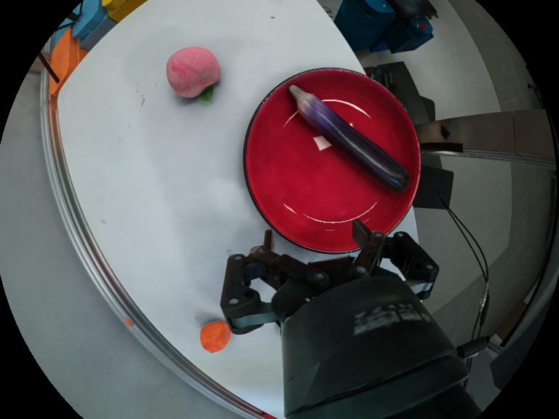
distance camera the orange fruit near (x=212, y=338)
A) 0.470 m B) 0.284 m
B
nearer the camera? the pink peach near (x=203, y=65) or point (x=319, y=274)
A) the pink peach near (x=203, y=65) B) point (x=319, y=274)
B
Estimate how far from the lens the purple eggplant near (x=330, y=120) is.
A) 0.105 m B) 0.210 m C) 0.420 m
B
